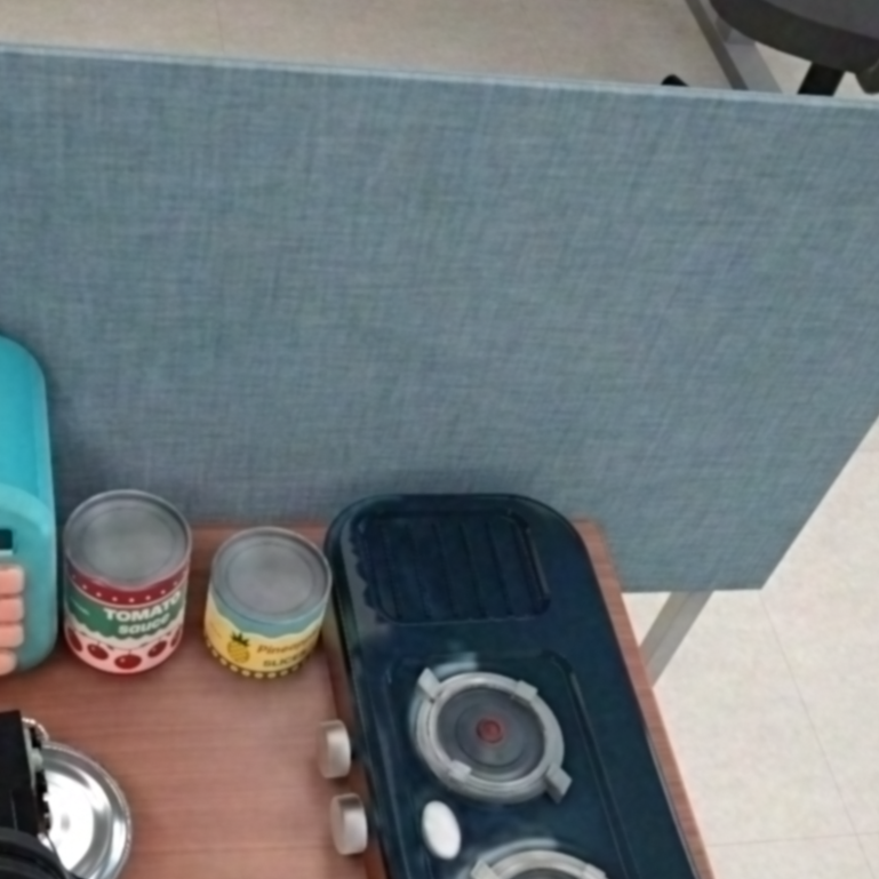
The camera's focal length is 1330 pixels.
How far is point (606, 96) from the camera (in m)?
0.61
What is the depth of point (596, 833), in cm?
67.1
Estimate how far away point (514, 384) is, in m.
0.76
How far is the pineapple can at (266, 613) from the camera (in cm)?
74.0
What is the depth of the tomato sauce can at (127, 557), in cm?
72.2
